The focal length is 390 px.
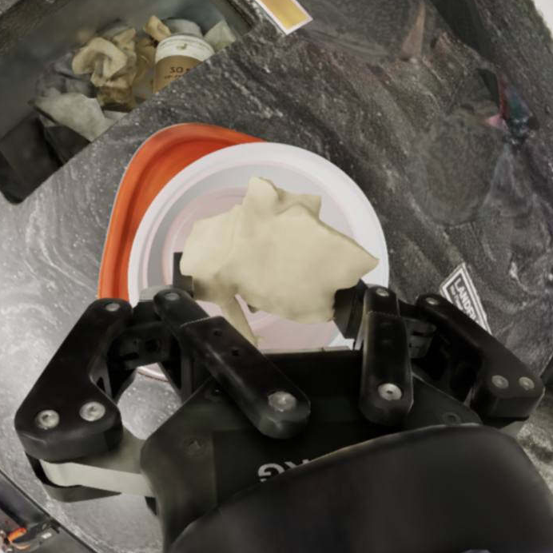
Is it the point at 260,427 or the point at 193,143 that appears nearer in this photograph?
the point at 260,427

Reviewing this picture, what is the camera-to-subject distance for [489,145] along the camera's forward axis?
34.6cm

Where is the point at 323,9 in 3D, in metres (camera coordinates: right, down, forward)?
(0.053, -0.224, 0.281)

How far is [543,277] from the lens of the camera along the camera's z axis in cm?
39.5

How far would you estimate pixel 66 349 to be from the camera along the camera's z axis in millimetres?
88

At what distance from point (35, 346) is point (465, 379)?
284 millimetres

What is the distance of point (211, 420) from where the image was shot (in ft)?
0.258

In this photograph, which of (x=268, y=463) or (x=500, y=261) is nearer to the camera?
(x=268, y=463)

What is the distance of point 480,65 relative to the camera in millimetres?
323

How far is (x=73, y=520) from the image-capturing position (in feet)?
0.938

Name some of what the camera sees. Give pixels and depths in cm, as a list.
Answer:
- crumpled paper (298, 284): 14.2 cm

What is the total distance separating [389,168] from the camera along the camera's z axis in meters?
0.316

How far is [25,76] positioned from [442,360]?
0.558 m

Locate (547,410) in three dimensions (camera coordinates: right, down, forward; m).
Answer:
(0.343, 0.154, 0.388)

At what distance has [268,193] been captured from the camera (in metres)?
0.139

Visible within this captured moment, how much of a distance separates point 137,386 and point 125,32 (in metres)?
0.430

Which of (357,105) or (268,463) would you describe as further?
(357,105)

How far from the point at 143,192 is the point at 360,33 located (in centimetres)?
23.6
